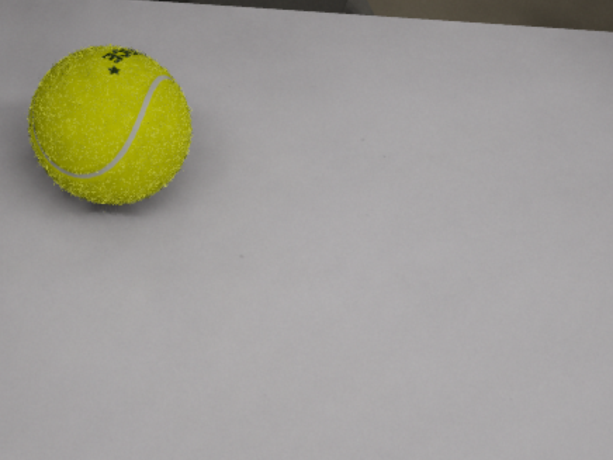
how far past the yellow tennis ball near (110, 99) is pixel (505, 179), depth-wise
0.126 m
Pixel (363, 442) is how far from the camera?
0.301 m
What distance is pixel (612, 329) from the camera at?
0.373 m
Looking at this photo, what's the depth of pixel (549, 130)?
0.466 m
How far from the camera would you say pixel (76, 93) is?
0.300 m
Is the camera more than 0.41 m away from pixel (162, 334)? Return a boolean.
false
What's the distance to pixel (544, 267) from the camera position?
0.388 m
